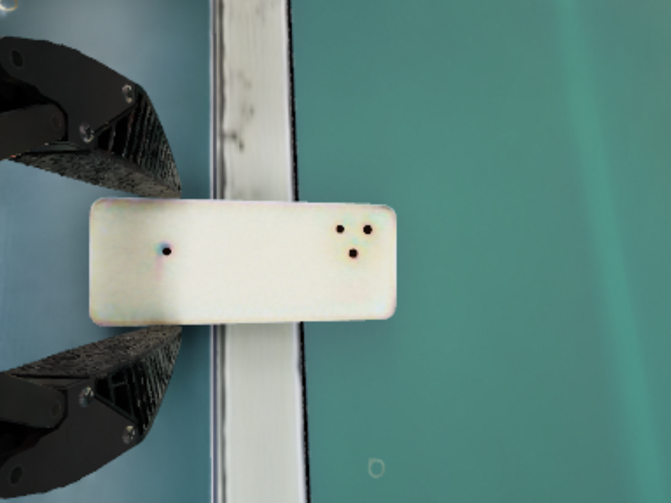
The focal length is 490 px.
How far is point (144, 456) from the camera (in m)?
0.200
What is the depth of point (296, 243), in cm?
20.2
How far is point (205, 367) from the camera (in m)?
0.215
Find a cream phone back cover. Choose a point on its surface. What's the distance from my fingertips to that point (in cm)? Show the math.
Where the fingertips would meet: pixel (174, 261), depth ~ 19.8 cm
Cream phone back cover: pixel (322, 259), depth ~ 20.4 cm
Forward = object depth - fingertip depth = 20.4 - 19.8 = 0.6 cm
Right of the fingertips ~ 6.0 cm
Down from the fingertips ~ -0.1 cm
Distance = sqrt(forward**2 + right**2 + down**2) = sqrt(0.6**2 + 6.0**2 + (-0.1)**2) = 6.0 cm
